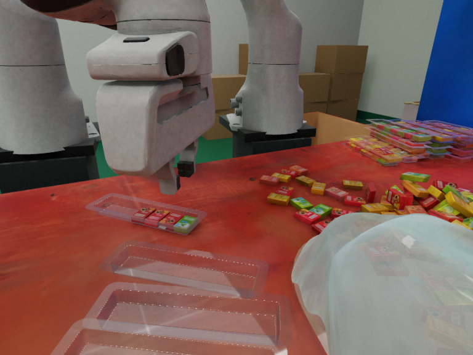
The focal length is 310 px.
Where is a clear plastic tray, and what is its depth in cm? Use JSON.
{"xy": [113, 207], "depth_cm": 37.5}
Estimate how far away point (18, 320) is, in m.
0.22
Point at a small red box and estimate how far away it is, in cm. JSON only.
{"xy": [305, 214], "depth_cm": 34.9}
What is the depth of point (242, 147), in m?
0.72
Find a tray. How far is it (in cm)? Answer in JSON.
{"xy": [196, 309], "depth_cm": 22.9}
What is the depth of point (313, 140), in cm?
128.1
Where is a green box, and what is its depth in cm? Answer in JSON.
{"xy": [303, 203], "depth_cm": 37.6}
